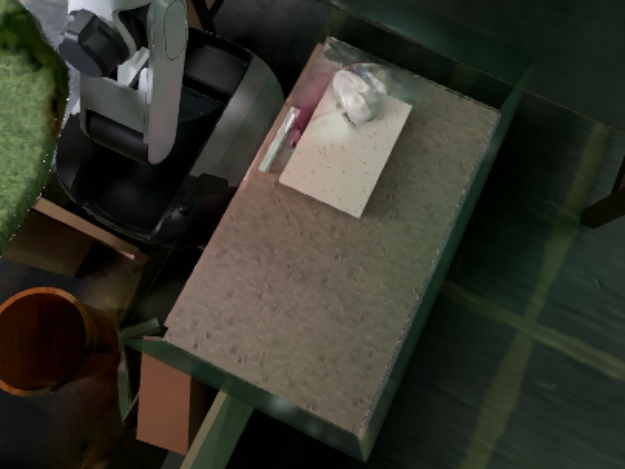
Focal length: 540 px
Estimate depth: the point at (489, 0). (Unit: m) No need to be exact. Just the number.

1.3

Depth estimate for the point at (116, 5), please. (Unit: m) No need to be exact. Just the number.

1.2

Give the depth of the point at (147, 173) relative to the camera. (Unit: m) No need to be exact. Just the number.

1.8

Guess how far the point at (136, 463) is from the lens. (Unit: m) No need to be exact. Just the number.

1.8

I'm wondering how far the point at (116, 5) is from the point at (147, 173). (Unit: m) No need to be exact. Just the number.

0.7

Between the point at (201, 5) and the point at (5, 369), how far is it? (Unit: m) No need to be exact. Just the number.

1.3

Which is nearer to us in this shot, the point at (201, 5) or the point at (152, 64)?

point at (152, 64)

